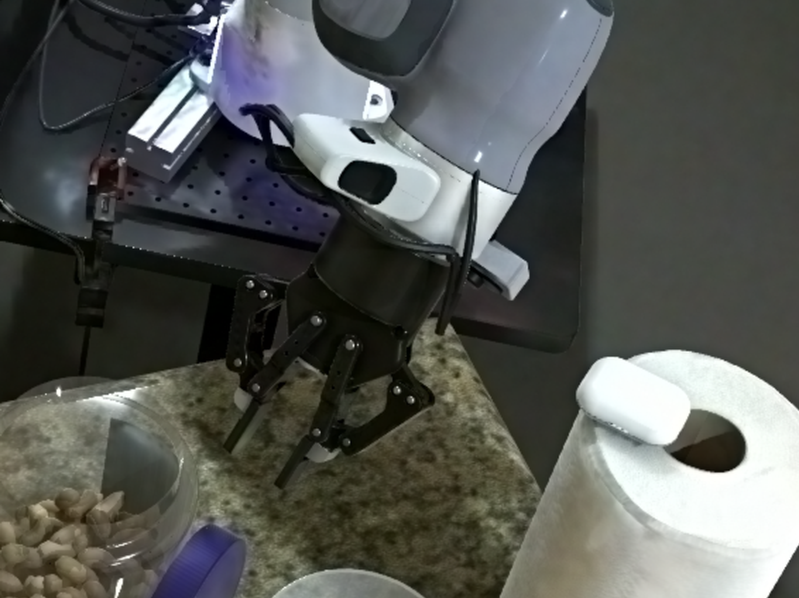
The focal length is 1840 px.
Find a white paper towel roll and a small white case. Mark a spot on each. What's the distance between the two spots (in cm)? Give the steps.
White paper towel roll: pixel (593, 590), depth ≈ 101.1 cm
Small white case: pixel (633, 411), depth ≈ 97.9 cm
Difference in the image plane ≈ 10.2 cm
Depth difference = 101.1 − 97.9 = 3.2 cm
Straight-line distance = √(difference in the image plane² + depth difference²) = √(10.2² + 3.2²) = 10.7 cm
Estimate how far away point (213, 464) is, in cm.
125.6
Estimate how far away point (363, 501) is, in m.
1.27
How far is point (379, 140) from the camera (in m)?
1.05
